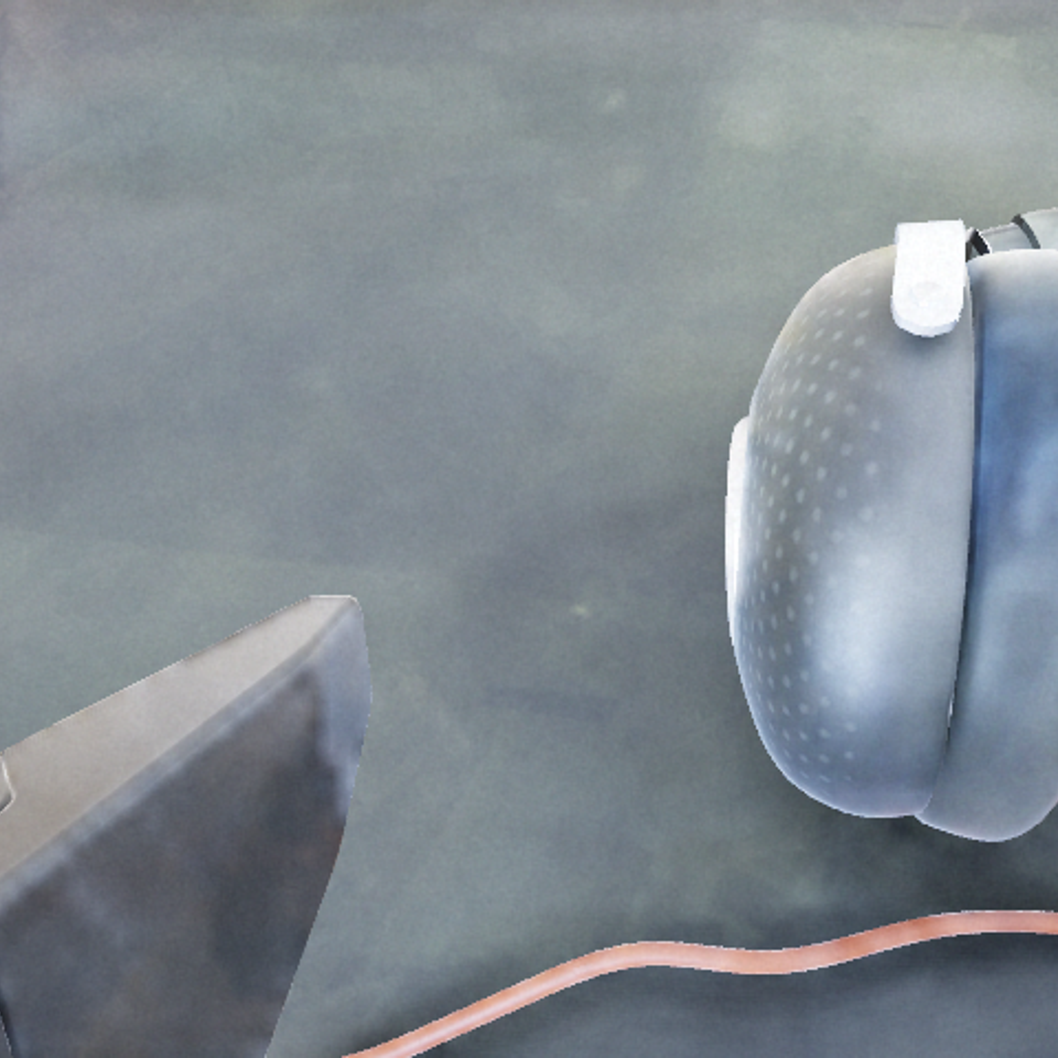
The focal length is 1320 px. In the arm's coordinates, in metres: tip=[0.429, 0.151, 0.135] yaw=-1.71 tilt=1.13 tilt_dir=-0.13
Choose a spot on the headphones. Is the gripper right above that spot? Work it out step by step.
Headphones: pixel (957, 589)
Going straight down, the gripper lands: below the image
Offset right in the image ≈ 0.027 m
Offset up in the image ≈ 0.051 m
Image right, in the arm's axes = (cos(yaw), sin(yaw)) = (cos(-1.71), sin(-1.71)) = (-0.139, -0.990)
Image up, in the arm's axes = (-sin(yaw), cos(yaw)) = (0.990, -0.139)
Move = offset right × image right + offset up × image up = 0.027 × (-0.139, -0.990) + 0.051 × (0.990, -0.139) = (0.047, -0.034) m
Target = tip + move = (0.429, 0.151) + (0.047, -0.034) = (0.476, 0.117) m
Length of the move = √(0.047² + (-0.034)²) = 0.058 m
Lined up (within 0.02 m)? 0.058 ≥ 0.02, so no
